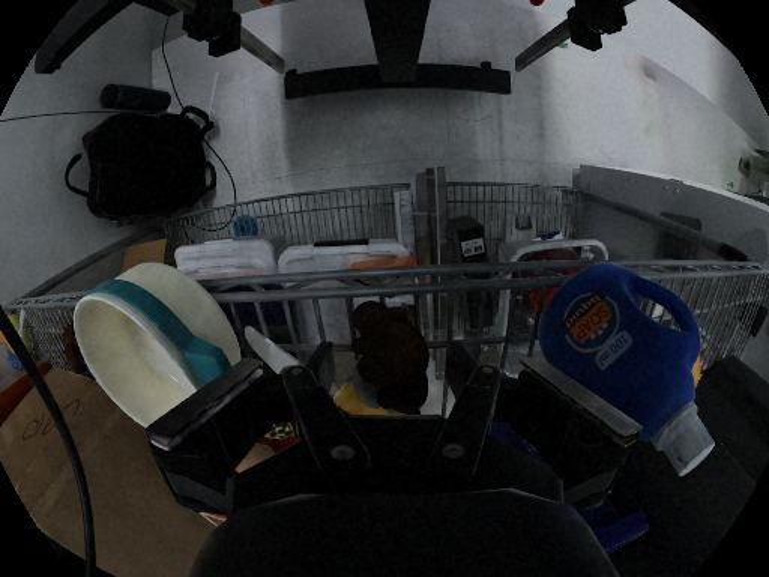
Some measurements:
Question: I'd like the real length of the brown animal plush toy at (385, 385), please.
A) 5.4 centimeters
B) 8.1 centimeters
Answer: A)

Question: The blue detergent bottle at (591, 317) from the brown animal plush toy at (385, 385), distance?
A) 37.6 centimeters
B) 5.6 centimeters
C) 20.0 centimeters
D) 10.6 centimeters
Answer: D)

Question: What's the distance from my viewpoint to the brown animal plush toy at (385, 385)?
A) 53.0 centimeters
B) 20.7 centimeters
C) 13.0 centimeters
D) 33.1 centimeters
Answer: C)

